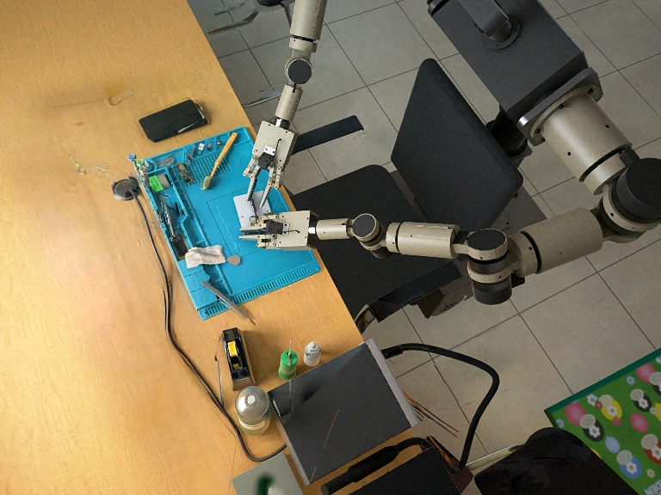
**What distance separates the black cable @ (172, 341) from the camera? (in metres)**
approximately 1.27 meters

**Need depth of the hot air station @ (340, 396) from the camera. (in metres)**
approximately 1.12 meters

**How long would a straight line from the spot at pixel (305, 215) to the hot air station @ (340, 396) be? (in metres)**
approximately 0.40 meters

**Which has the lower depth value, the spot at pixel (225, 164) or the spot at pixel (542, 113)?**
the spot at pixel (542, 113)

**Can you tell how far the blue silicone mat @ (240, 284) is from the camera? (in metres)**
approximately 1.35 meters

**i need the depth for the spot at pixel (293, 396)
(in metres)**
approximately 1.11 meters

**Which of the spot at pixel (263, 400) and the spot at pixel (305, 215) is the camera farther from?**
the spot at pixel (305, 215)

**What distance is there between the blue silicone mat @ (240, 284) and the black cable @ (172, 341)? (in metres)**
approximately 0.20 meters

